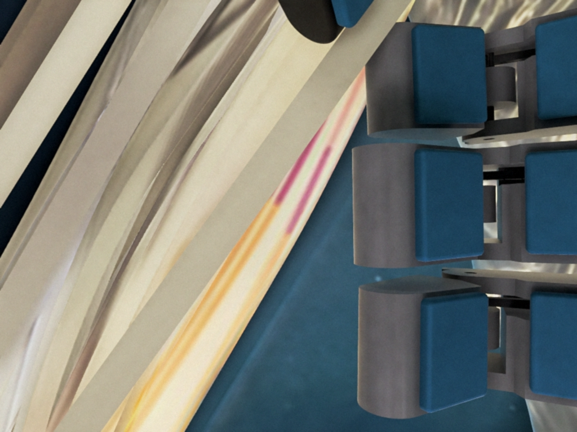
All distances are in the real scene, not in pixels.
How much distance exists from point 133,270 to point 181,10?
93 mm

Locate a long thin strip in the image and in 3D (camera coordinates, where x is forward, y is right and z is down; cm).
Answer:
(199,252), at (9.8, -2.0, 0.8)

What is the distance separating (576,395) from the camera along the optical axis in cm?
9.0

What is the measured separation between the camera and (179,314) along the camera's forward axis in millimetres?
96

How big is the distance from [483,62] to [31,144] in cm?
12.5

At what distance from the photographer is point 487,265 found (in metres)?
0.213

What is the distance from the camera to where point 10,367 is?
15.7 centimetres

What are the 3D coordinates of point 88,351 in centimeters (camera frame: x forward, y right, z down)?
(16.1, -7.4, 5.1)

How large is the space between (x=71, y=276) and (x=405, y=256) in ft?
0.425

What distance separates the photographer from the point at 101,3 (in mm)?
125

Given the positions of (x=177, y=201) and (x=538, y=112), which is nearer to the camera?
(x=538, y=112)

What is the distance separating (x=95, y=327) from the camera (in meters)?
0.161

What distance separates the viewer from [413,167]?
8.4 cm

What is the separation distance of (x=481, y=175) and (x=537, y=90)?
0.029m

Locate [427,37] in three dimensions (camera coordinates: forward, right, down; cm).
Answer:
(9.7, 3.1, -4.0)

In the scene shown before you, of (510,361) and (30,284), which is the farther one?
(30,284)

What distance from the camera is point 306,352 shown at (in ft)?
0.653

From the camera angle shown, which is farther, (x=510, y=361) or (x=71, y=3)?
(x=71, y=3)
